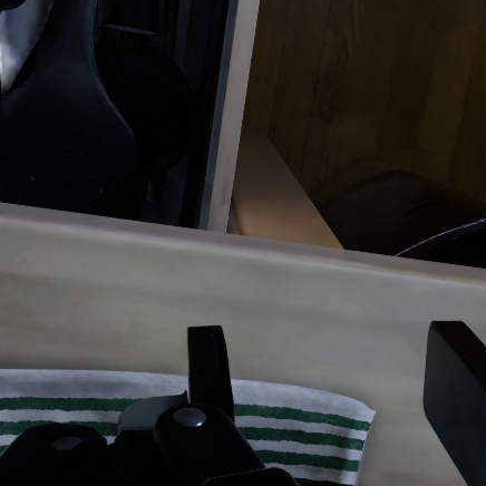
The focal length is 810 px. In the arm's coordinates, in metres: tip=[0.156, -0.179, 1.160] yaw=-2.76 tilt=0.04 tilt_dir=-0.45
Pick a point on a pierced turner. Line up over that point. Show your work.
Pierced turner: pixel (73, 89)
Going straight down, the gripper lands at: (209, 74)
Error right in the image ≈ -0.089 m
Error up in the image ≈ 0.037 m
Image right, in the arm's axes = (cos(yaw), sin(yaw)) = (cos(-2.76), sin(-2.76)) = (-0.928, -0.372)
Image up, in the arm's axes = (-sin(yaw), cos(yaw)) = (0.372, -0.928)
Move = error right * image right + error up * image up = -0.089 * (-0.928, -0.372) + 0.037 * (0.372, -0.928) = (0.096, -0.001) m
Goal = tip + move = (0.156, -0.179) + (0.096, -0.001) = (0.252, -0.180) m
Distance to move = sqrt(0.096^2 + (-0.001)^2) = 0.096 m
Already lined up (within 0.02 m)? 0.096 >= 0.02, so no
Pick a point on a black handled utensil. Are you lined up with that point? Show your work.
Black handled utensil: pixel (168, 1)
Going straight down, the gripper lands at: (209, 74)
Error right in the image ≈ -0.039 m
Error up in the image ≈ 0.081 m
Image right, in the arm's axes = (cos(yaw), sin(yaw)) = (cos(-2.76), sin(-2.76)) = (-0.928, -0.372)
Image up, in the arm's axes = (-sin(yaw), cos(yaw)) = (0.372, -0.928)
Move = error right * image right + error up * image up = -0.039 * (-0.928, -0.372) + 0.081 * (0.372, -0.928) = (0.066, -0.061) m
Goal = tip + move = (0.156, -0.179) + (0.066, -0.061) = (0.222, -0.240) m
Distance to move = sqrt(0.066^2 + (-0.061)^2) = 0.090 m
Lined up (within 0.02 m)? 0.090 >= 0.02, so no
